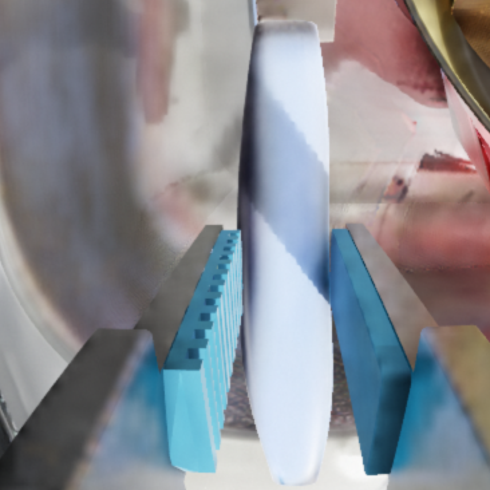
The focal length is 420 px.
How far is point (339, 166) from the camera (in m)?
0.21
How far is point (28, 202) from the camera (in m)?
0.12
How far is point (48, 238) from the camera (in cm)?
12.6
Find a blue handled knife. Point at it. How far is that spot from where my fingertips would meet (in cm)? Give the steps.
Where the fingertips would meet: at (284, 263), depth ~ 8.7 cm
Blue handled knife: at (283, 83), depth ~ 7.7 cm
Forward = object depth - fingertip depth = 7.7 - 8.7 = -1.0 cm
Right of the fingertips ~ 0.0 cm
Down from the fingertips ~ -3.5 cm
Total distance = sqrt(forward**2 + right**2 + down**2) = sqrt((-1.0)**2 + 0.0**2 + (-3.5)**2) = 3.6 cm
